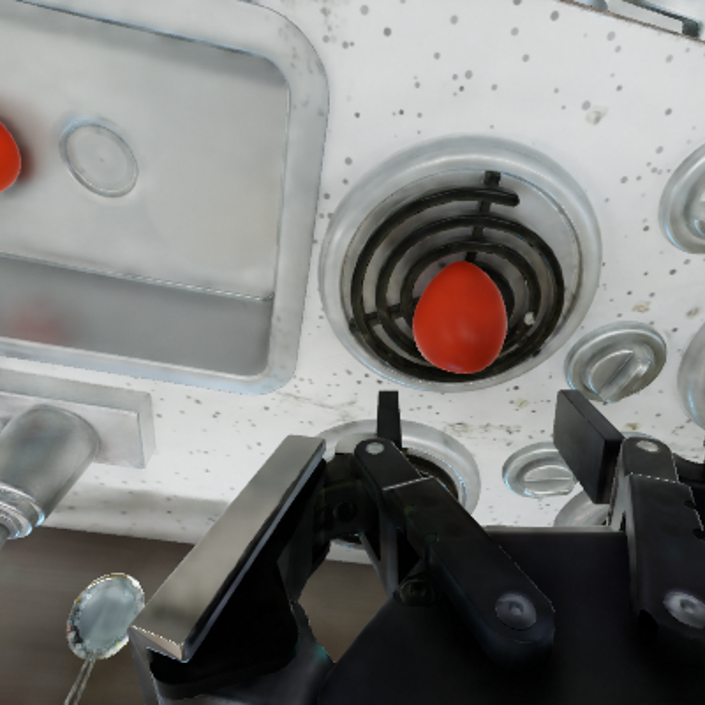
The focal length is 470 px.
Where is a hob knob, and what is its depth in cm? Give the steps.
Pixel: (624, 374)
Edges: (593, 393), (643, 343)
Size in the image = sqrt((643 - 593)^2 + (393 - 343)^2) = 71 px
True size ≈ 3.6 cm
Distance = focal length * true size / size in the image = 470 * 3.6 / 71 = 23.8 cm
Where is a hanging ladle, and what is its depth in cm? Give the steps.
Pixel: (108, 614)
Edges: (67, 626), (119, 650)
Size in the image = sqrt((119 - 67)^2 + (650 - 626)^2) = 57 px
True size ≈ 3.3 cm
Distance = focal length * true size / size in the image = 470 * 3.3 / 57 = 27.2 cm
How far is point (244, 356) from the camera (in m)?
0.275
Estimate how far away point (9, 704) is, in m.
0.277
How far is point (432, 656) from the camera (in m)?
0.068
